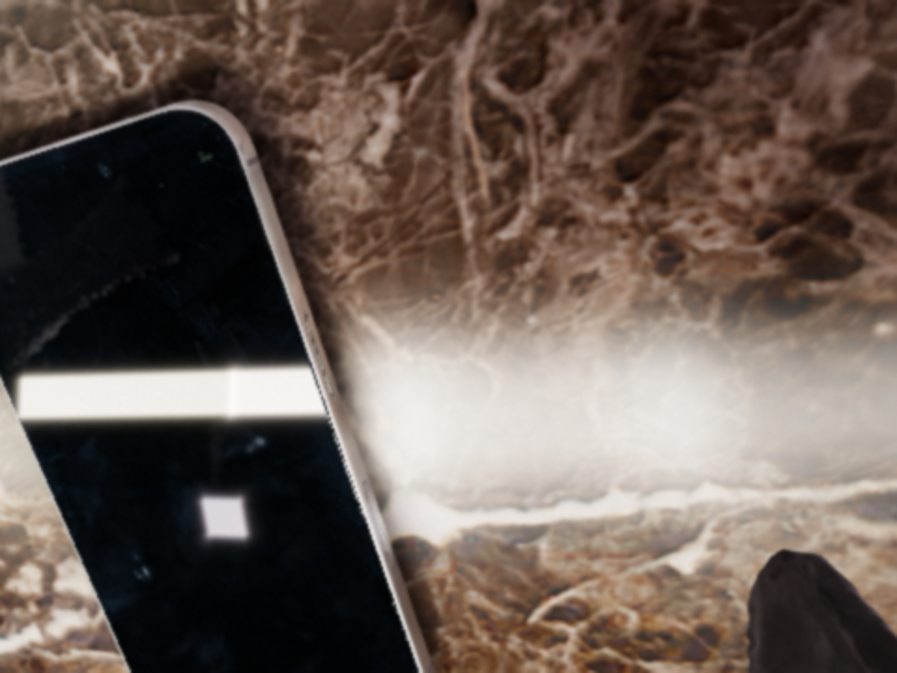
the black phone at (212, 447) depth (from camera) (m) = 0.213
sideways alignment to the surface at (598, 614) (m; use signs: + is right) = 0.051
L/R of the surface at (808, 4) w.r.t. gripper = right
camera depth of the surface at (598, 614) (m) = 0.221
L/R of the black phone at (212, 447) w.r.t. gripper = left
the surface at (455, 414) horizontal side vs hand = right
